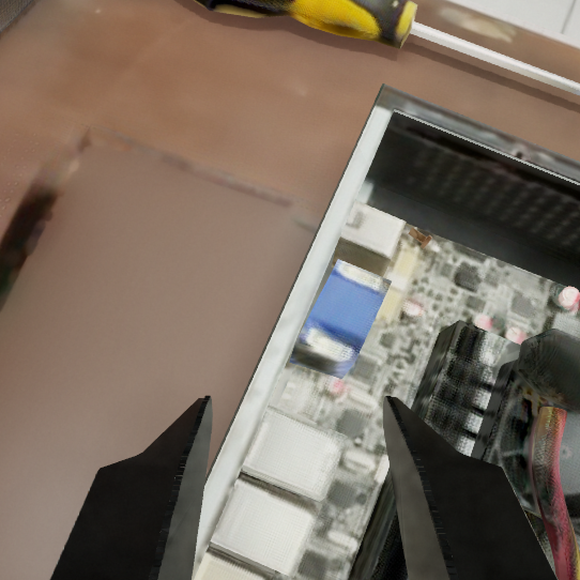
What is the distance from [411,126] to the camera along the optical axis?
0.222 m

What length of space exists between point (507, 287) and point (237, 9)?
0.157 meters

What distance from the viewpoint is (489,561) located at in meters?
0.078

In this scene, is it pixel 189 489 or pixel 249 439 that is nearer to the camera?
pixel 189 489

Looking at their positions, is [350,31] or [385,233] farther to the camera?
[350,31]

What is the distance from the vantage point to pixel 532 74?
271 mm

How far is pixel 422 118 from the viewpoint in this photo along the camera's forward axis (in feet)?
0.680

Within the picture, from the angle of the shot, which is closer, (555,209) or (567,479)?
(567,479)

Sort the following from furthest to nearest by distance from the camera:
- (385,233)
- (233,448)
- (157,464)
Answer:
(385,233) > (233,448) > (157,464)

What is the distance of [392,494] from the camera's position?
0.658ft

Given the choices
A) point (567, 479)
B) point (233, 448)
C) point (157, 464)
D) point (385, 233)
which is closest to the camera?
point (157, 464)

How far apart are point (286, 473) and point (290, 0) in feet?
0.615

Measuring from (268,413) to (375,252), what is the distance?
0.064m

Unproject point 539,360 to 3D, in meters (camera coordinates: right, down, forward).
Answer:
(0.071, 0.020, 0.182)

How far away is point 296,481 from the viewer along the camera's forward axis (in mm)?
195

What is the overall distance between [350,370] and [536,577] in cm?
15.0

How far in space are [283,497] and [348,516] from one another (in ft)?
0.116

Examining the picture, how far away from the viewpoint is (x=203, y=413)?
0.389 feet

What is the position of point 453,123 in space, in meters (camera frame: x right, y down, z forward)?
(0.051, -0.052, 0.207)

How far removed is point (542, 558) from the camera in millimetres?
79

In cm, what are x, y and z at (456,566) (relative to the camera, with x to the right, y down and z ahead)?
(2.0, 3.4, 7.8)

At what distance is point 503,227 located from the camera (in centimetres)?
25.3

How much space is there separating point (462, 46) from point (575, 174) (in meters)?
0.095
